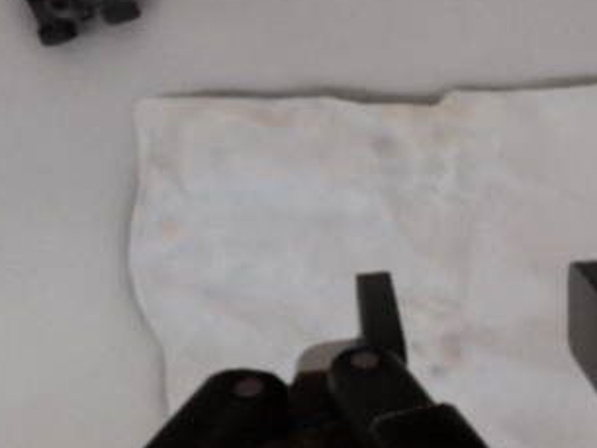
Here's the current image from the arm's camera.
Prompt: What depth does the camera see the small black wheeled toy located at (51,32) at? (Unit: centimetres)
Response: Around 28.0 cm

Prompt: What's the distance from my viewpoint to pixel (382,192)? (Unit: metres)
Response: Around 0.293 m

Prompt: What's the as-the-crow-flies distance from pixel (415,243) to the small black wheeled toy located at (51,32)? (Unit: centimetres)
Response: Around 15.3 cm

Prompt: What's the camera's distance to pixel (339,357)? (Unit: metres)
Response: Around 0.125 m

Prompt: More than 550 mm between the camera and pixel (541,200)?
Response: No

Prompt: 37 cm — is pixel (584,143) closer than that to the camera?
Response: Yes

